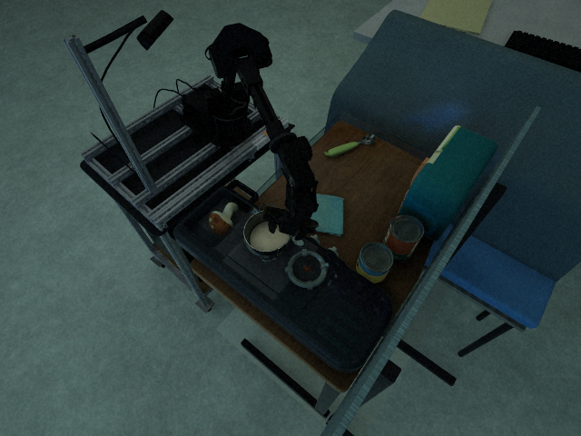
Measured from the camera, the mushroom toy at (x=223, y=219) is 0.759 metres away.
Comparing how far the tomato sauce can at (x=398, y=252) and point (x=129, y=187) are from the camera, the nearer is the tomato sauce can at (x=398, y=252).
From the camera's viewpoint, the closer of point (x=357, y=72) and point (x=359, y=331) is point (x=359, y=331).
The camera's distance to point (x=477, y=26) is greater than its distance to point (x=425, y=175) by 0.517 metres.
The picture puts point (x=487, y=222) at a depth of 0.972 metres.
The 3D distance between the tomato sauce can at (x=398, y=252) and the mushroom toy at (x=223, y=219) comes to 0.374 metres.
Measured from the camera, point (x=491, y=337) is 1.090 metres away.
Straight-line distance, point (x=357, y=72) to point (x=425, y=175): 0.502 metres.
